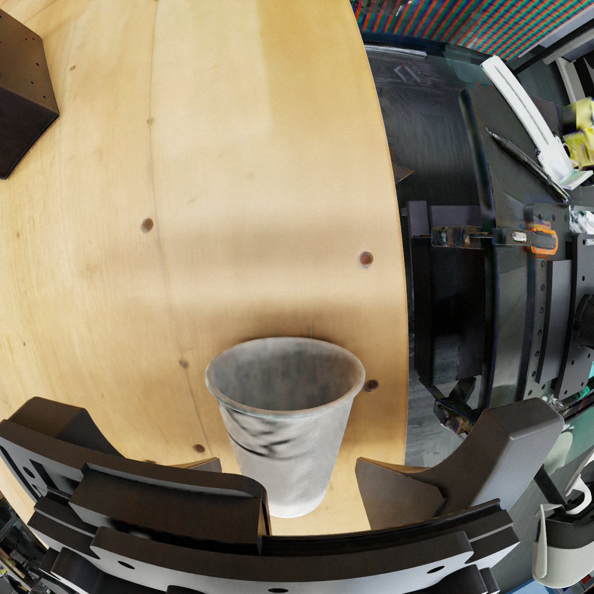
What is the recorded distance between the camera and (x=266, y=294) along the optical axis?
16.6 centimetres

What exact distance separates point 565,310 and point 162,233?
0.39m

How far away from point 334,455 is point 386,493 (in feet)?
0.14

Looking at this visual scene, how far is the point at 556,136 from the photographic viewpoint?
20.8 cm

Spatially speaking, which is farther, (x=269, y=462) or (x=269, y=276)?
(x=269, y=276)

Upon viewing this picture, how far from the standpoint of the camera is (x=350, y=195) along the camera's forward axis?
0.514 ft

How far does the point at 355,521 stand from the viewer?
0.669ft

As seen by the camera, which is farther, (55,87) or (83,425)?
(55,87)

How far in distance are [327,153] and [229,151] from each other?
0.06 m

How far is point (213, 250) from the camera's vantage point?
16.1 cm

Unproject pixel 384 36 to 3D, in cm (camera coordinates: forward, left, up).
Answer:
(74.0, -32.3, 96.9)

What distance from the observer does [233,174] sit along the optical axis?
0.15 metres

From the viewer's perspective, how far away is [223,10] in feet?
0.42

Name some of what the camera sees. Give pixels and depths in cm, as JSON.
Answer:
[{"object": "pen", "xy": [509, 145], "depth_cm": 20.8}, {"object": "white bracket", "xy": [540, 131], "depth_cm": 21.0}, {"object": "white paper cup", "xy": [292, 387], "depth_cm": 17.4}]

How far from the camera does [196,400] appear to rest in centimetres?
17.8

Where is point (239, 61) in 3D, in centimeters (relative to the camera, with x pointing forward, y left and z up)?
(13.9, 3.6, 14.8)

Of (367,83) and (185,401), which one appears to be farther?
(185,401)

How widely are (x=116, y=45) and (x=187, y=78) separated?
8.5cm
